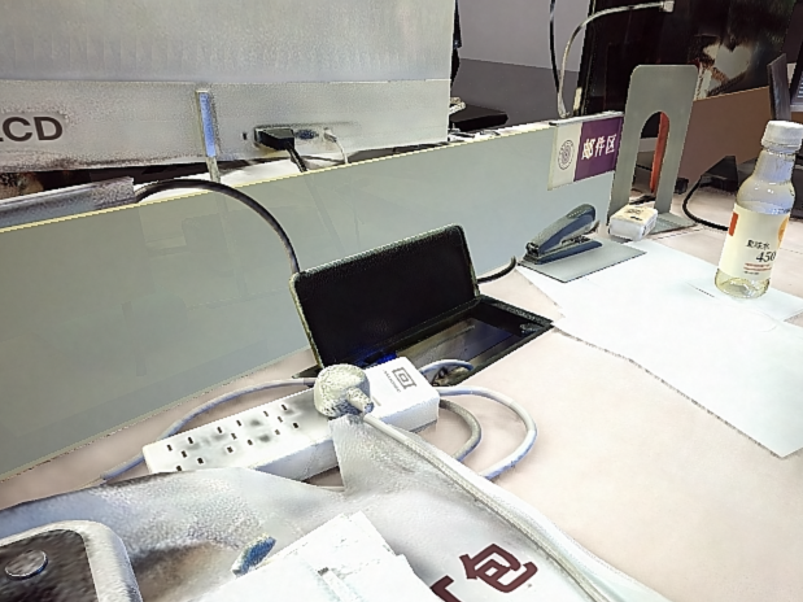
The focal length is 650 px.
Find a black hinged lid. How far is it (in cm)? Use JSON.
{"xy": [340, 331], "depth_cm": 60.0}
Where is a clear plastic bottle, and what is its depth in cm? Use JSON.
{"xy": [753, 245], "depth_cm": 76.5}
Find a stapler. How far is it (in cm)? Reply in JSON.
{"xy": [546, 247], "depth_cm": 84.6}
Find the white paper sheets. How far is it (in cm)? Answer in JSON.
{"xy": [764, 362], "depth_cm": 66.1}
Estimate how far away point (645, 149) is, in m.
1.56
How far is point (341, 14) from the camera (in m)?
0.70
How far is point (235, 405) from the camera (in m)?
0.54
